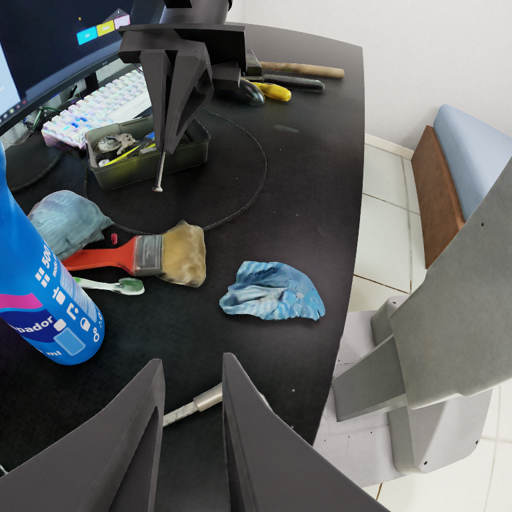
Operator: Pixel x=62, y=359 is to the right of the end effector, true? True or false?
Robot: false
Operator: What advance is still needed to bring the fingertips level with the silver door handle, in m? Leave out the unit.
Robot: 0.088
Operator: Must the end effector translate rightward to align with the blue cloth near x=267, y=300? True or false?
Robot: true
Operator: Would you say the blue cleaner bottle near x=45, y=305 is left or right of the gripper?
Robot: left
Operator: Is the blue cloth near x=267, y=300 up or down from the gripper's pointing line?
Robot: down
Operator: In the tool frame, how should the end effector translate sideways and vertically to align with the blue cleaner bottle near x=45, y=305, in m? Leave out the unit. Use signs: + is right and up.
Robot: -0.103, -0.031
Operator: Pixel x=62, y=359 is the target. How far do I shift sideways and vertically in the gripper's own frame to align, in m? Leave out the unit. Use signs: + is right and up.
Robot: -0.119, -0.101
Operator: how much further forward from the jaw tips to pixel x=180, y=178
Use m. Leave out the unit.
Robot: 0.327
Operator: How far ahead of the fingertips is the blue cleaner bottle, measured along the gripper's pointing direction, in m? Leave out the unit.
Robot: 0.079
